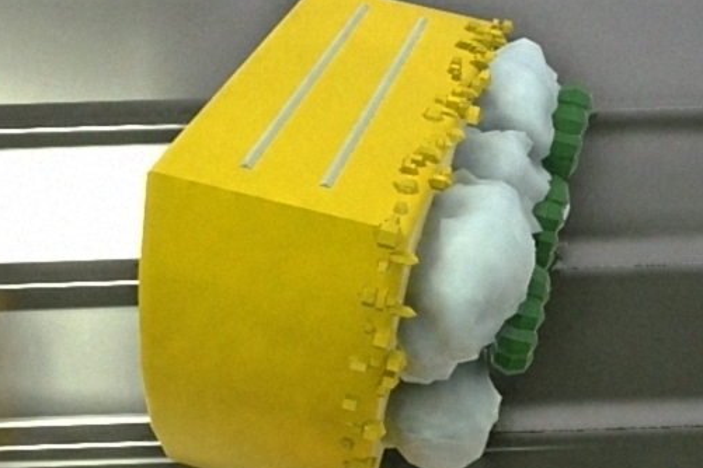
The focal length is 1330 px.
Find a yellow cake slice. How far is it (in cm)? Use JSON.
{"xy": [299, 209], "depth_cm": 12.4}
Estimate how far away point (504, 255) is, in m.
0.13
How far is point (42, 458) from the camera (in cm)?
16.4
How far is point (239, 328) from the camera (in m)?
0.13
